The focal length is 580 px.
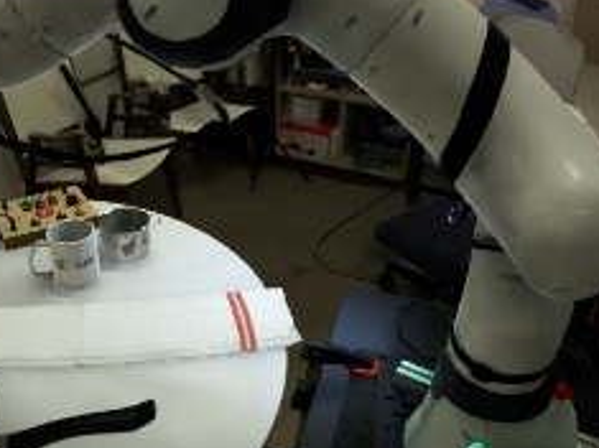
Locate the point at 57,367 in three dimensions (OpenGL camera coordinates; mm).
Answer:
(-336, -212, -763)

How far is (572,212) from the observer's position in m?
0.362

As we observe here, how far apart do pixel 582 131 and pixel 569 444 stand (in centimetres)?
35.0

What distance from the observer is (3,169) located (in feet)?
7.055

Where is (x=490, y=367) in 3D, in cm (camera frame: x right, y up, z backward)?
(18.1, -13.3, -51.7)

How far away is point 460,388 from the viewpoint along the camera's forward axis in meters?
0.545

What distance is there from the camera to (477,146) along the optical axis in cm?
40.9

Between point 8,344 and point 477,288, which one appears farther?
point 8,344

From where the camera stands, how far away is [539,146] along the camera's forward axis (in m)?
0.386

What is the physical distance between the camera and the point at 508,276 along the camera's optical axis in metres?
0.514

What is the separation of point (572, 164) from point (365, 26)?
17.3cm

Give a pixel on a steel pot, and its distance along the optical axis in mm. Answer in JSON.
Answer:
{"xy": [128, 243], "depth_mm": 979}

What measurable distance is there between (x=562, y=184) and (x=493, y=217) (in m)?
0.063

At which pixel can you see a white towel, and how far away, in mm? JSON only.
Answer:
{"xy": [123, 329], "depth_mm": 848}

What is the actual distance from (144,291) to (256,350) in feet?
0.751

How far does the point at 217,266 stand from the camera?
1025 millimetres

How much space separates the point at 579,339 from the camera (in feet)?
2.779
